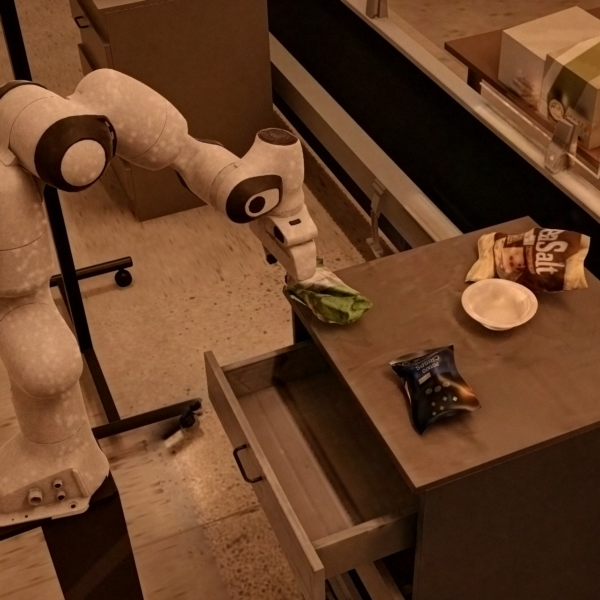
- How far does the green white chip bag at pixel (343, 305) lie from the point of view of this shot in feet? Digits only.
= 6.5
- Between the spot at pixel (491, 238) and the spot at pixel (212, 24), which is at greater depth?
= spot at pixel (212, 24)
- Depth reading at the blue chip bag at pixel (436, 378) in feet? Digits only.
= 5.9
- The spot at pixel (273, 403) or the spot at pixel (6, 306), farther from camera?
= spot at pixel (273, 403)
